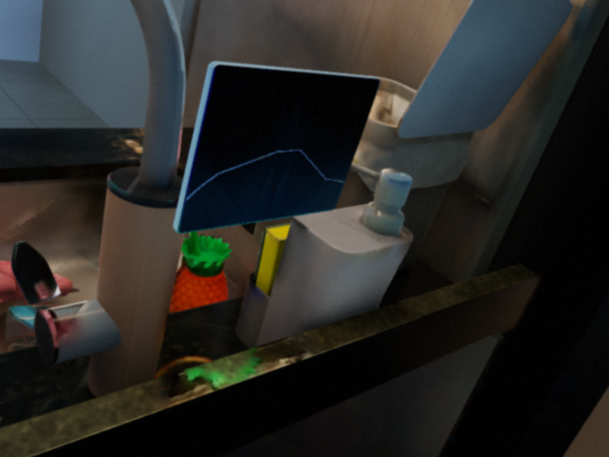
Depth to the steel tap at (138, 267), please. In centimeters, please. Reply in plain English.
The camera sees the steel tap at (138, 267) at a depth of 40.6 cm.
Depth to the tap spout at (166, 138), please. In centimeters, please. Reply in plain English.
The camera sees the tap spout at (166, 138) at a depth of 38.2 cm.
Depth to the grey trash bin at (507, 31), please. In centimeters, please. Reply in plain English.
The camera sees the grey trash bin at (507, 31) at a depth of 57.4 cm.
Depth to the dark rectangular panel at (267, 120), please. In centimeters, please. Reply in plain English.
The camera sees the dark rectangular panel at (267, 120) at a depth of 31.0 cm.
Depth to the black tap lever at (26, 272), please. In centimeters, please. Reply in plain English.
The camera sees the black tap lever at (26, 272) at a depth of 41.5 cm.
Depth to the point at (244, 337), please. In centimeters, please. Reply in plain English.
The camera sees the point at (244, 337) at a depth of 56.9 cm.
